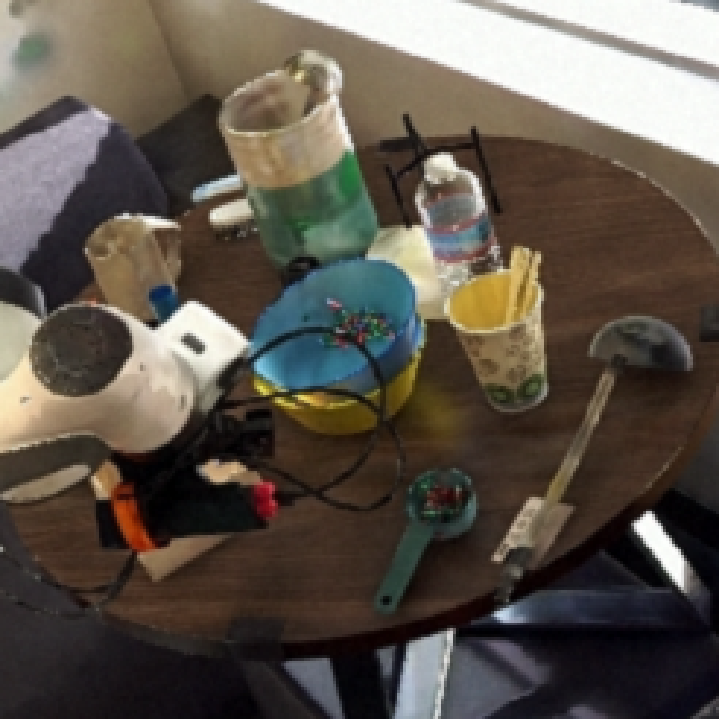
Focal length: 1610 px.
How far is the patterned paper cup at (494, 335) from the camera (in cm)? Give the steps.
True span: about 13.2 cm
Opposite edges: (490, 272), (500, 411)
Span in the image = sqrt((500 - 490)^2 + (411 - 272)^2) = 139 px
Depth = focal length * true span / span in the image = 1610 * 13.2 / 139 = 152.9 cm
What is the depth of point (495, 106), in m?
2.406
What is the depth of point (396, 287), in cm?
159.6
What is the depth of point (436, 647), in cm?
186.9
